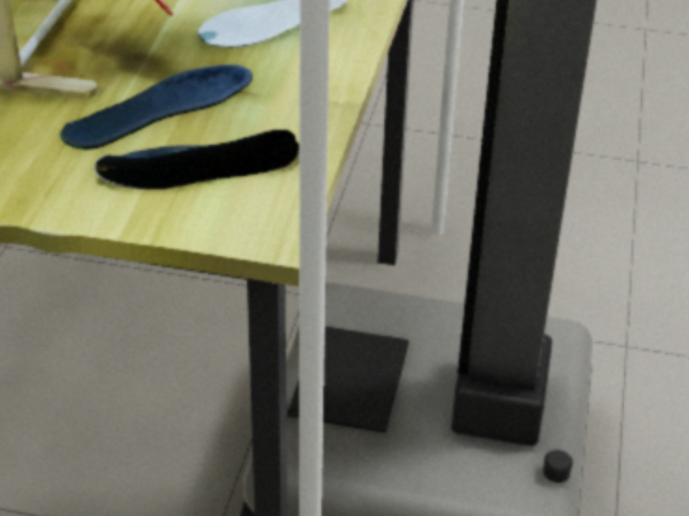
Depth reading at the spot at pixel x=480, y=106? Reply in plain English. Its depth is about 2.93 m.
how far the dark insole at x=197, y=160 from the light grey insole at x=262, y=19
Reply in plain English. 0.33 m
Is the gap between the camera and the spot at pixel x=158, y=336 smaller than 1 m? No.
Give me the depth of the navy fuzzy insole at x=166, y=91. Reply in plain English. Roughly 1.56 m from the viewpoint.
